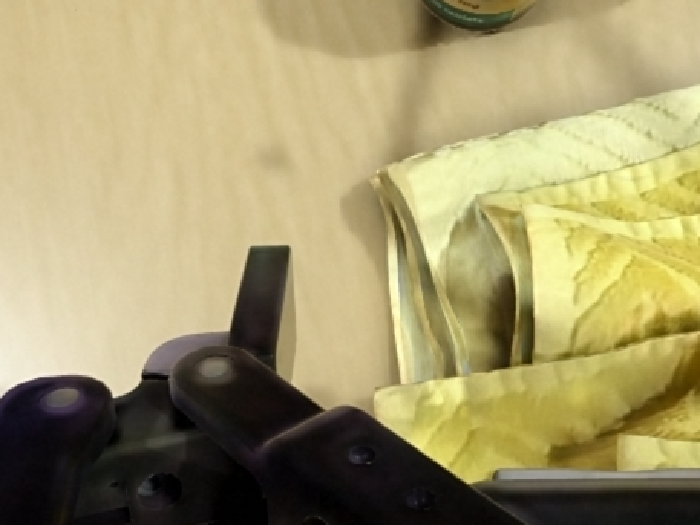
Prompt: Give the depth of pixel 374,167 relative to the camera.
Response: 29 cm

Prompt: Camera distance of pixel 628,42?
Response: 30 cm

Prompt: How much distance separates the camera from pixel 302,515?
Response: 9 cm

